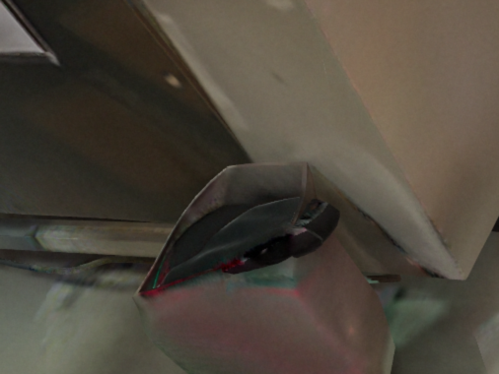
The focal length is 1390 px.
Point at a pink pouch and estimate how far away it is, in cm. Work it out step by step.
Pixel: (293, 326)
Endpoints: (170, 359), (353, 262)
Apparent size = √((353 − 170)² + (359 − 262)²) = 207 px
Actual size ≈ 19.6 cm
Distance = focal length × actual size / apparent size = 1390 × 19.6 / 207 = 131.6 cm
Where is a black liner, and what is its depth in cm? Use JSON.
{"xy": [264, 236], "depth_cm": 121.6}
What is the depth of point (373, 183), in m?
1.258
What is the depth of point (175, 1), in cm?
117.4
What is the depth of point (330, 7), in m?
1.127
